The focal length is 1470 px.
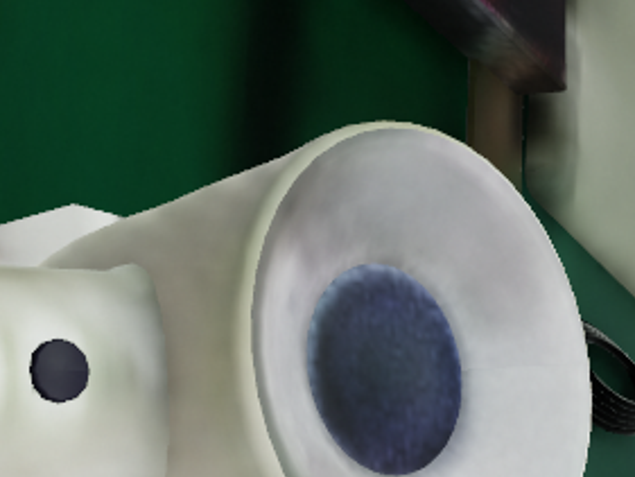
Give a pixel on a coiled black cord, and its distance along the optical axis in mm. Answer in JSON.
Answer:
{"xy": [633, 417], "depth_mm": 1071}

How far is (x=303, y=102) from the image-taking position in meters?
0.83

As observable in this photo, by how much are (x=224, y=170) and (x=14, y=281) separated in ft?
1.75

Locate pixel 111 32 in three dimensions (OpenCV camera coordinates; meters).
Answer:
(-0.098, -0.098, 0.700)

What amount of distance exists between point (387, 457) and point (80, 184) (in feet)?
1.45

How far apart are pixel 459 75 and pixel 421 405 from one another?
76.0cm

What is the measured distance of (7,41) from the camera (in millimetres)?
640

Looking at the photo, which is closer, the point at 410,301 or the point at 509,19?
the point at 410,301

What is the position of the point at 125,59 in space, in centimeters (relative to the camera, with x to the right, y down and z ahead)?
(-9.2, -8.6, 70.4)

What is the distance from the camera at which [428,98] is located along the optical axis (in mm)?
947

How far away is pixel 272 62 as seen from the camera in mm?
807

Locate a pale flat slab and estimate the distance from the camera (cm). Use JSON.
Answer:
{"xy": [624, 161], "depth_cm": 112.8}

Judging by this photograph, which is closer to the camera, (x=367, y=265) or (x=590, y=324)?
(x=367, y=265)

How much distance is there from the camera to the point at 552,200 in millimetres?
1047

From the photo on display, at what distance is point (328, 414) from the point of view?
232 mm

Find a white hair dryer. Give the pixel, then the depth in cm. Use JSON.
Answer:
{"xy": [410, 430], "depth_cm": 24.3}

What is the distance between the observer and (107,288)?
0.23 metres

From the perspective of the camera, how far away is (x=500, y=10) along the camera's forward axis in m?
0.95

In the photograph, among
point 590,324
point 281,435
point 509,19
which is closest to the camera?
point 281,435

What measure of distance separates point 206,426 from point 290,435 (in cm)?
1.3
